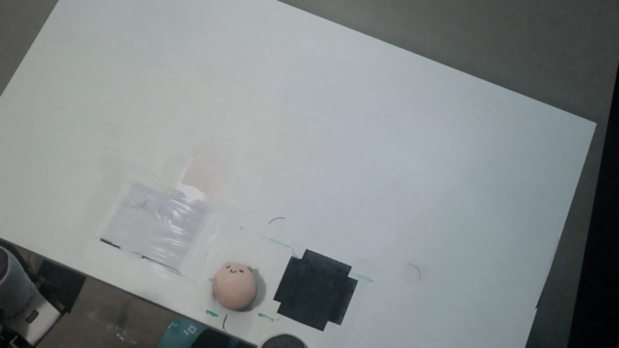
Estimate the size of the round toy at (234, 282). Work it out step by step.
Physical size ≈ 9.7 cm
Opposite edges: (234, 262), (234, 309)
Apparent size = 309 - 262 = 47 px
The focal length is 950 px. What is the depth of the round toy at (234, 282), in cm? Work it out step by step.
Distance = focal length · physical size / apparent size = 950 · 9.7 / 47 = 196.1 cm
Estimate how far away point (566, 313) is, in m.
2.79
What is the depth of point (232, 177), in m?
2.08
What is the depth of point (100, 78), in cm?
215.6
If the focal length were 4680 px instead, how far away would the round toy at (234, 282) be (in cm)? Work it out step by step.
Distance = focal length · physical size / apparent size = 4680 · 9.7 / 47 = 965.9 cm
